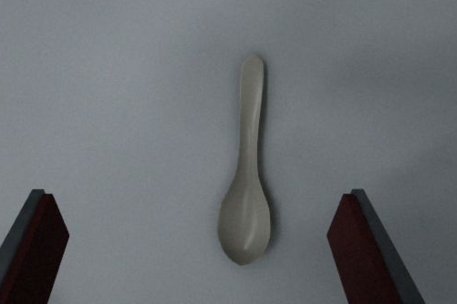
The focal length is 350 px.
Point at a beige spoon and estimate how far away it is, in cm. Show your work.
Pixel: (237, 224)
Edge pixels: (243, 59), (243, 264)
Size in pixels = 264 − 59 = 205 px
Actual size ≈ 14.0 cm
Distance = focal length × actual size ÷ size in pixels = 350 × 14.0 ÷ 205 = 23.9 cm
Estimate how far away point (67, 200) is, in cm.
29.1
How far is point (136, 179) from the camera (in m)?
0.268
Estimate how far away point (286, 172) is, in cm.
23.5
